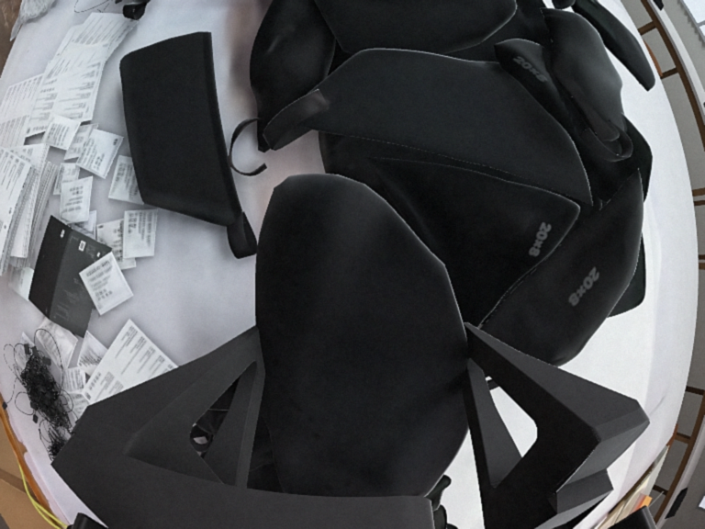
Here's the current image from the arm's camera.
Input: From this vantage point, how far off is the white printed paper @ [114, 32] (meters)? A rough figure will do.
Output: 0.19 meters
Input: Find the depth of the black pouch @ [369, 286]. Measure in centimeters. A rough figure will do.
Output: 8 centimeters
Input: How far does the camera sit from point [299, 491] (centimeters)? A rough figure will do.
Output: 11 centimeters
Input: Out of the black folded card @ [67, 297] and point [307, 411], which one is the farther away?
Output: The black folded card @ [67, 297]
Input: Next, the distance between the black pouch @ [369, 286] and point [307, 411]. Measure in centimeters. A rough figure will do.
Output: 6 centimeters
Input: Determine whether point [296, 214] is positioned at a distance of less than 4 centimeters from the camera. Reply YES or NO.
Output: NO
